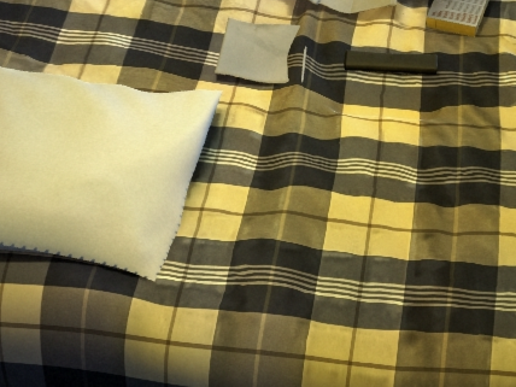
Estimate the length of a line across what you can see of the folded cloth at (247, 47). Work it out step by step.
Real span: about 13.6 cm
Edge pixels: (222, 42), (286, 55)
Span in the image = sqrt((286 - 222)^2 + (55 - 42)^2) = 65 px
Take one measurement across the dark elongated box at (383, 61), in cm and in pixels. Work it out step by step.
Real span: about 18.8 cm
Edge pixels: (343, 60), (437, 64)
Span in the image = sqrt((437 - 343)^2 + (64 - 60)^2) = 94 px
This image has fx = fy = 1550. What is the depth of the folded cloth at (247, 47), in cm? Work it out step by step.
Distance from the camera = focal length * real span / span in the image = 1550 * 13.6 / 65 = 324.3 cm
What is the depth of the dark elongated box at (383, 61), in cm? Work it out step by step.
Distance from the camera = focal length * real span / span in the image = 1550 * 18.8 / 94 = 310.0 cm
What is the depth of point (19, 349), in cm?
264.9
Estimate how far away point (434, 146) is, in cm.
290.2
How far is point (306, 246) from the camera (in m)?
2.70
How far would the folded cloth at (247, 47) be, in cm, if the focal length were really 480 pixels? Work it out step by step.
Distance from the camera = focal length * real span / span in the image = 480 * 13.6 / 65 = 100.4 cm
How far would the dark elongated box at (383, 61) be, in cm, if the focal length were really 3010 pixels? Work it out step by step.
Distance from the camera = focal length * real span / span in the image = 3010 * 18.8 / 94 = 602.0 cm
